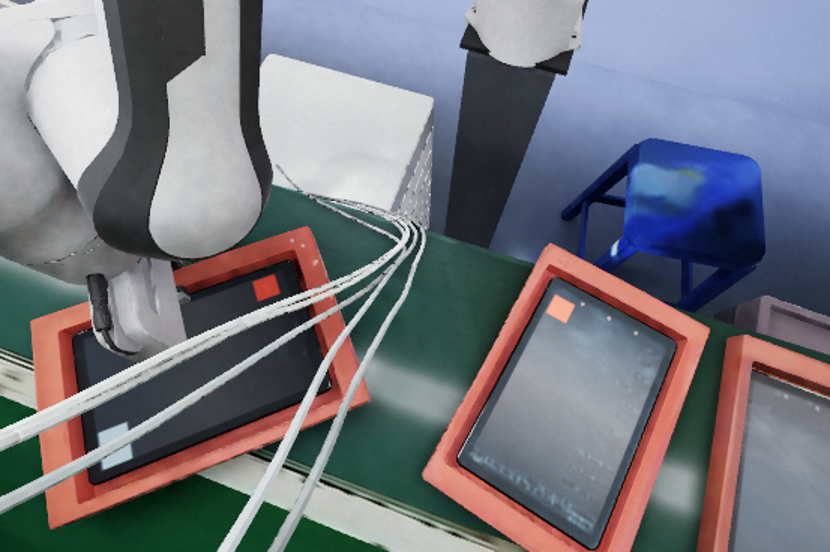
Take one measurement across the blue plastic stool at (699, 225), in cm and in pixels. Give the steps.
Real size ~ 40.7 cm
Opposite edges: (602, 174), (762, 259)
Apparent size = sqrt((762 - 602)**2 + (259 - 174)**2) = 181 px
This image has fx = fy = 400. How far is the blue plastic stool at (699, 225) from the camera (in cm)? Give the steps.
Depth = focal length * real size / apparent size = 400 * 40.7 / 181 = 89.9 cm
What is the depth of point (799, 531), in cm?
39.8
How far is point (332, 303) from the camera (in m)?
0.437
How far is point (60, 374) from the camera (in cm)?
40.7
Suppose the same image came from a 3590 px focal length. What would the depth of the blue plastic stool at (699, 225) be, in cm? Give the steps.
Depth = focal length * real size / apparent size = 3590 * 40.7 / 181 = 807.3 cm
